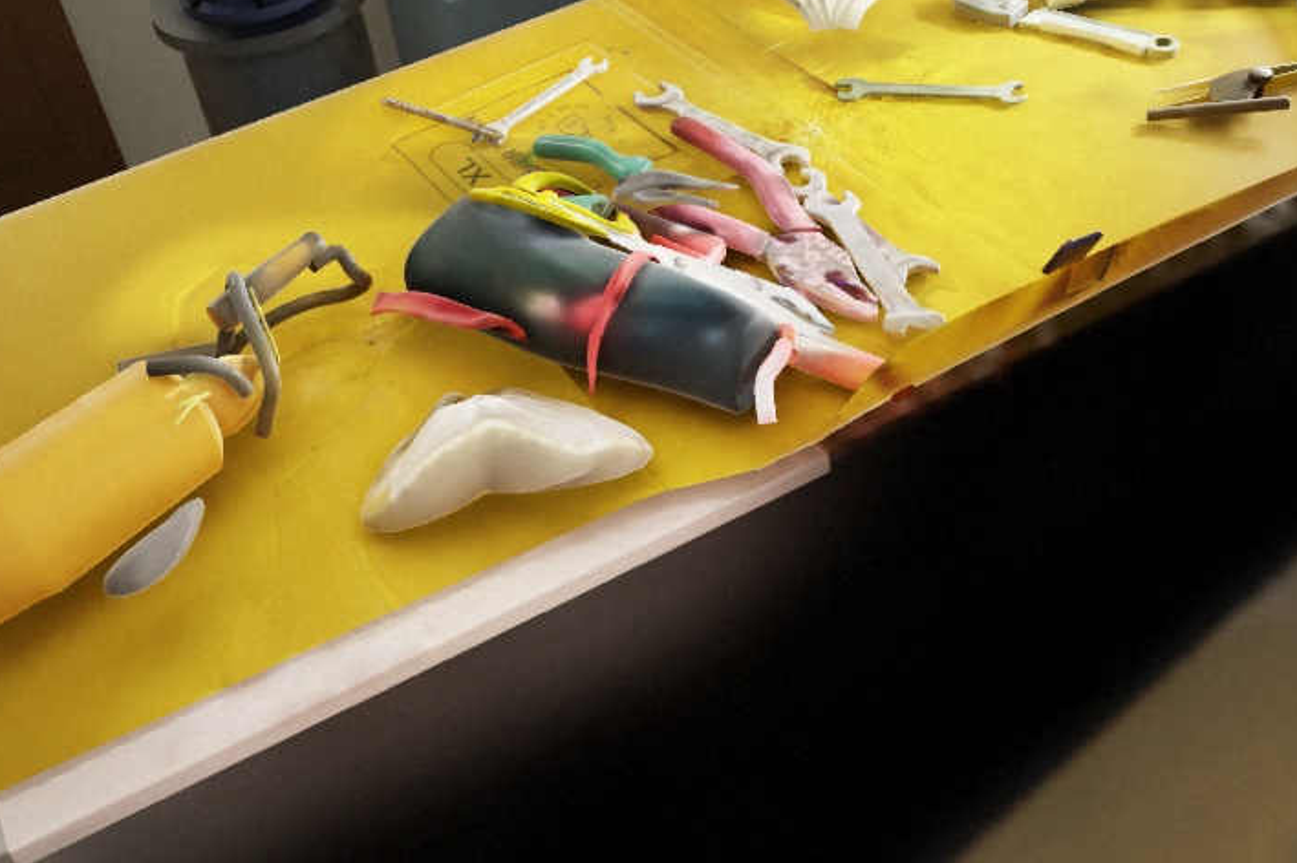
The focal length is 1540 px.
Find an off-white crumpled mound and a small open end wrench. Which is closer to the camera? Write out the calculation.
Off-white crumpled mound: at (493, 461), depth ≈ 73.1 cm
Small open end wrench: at (1001, 90), depth ≈ 94.7 cm
Comparison: 73.1 < 94.7
Answer: off-white crumpled mound
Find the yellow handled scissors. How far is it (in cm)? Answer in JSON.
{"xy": [626, 231], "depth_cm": 84.6}
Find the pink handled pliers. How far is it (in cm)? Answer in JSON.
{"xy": [791, 251], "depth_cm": 84.8}
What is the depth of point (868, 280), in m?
0.828
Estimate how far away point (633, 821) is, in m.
0.880
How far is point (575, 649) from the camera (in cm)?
76.5
